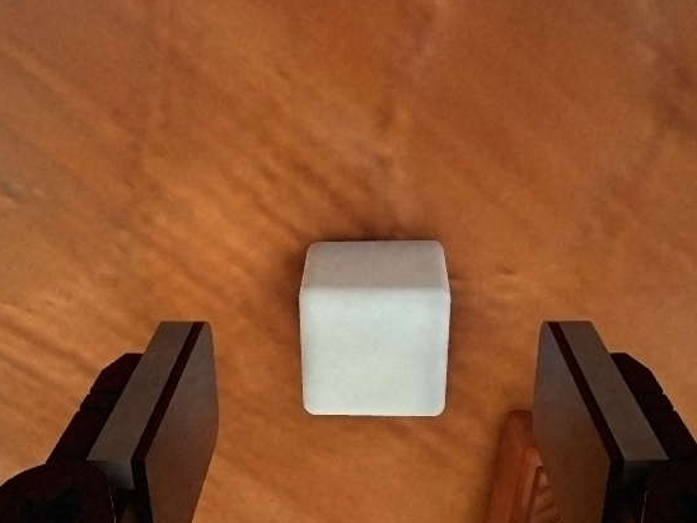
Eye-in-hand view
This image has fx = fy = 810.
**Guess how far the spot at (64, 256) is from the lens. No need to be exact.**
15 centimeters

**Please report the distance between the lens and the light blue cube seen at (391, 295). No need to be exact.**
13 centimeters

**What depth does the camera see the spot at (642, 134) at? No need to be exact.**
14 centimeters

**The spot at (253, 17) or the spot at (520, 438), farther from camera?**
the spot at (520, 438)

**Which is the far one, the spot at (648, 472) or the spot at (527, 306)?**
the spot at (527, 306)

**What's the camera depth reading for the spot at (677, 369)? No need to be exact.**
16 centimeters

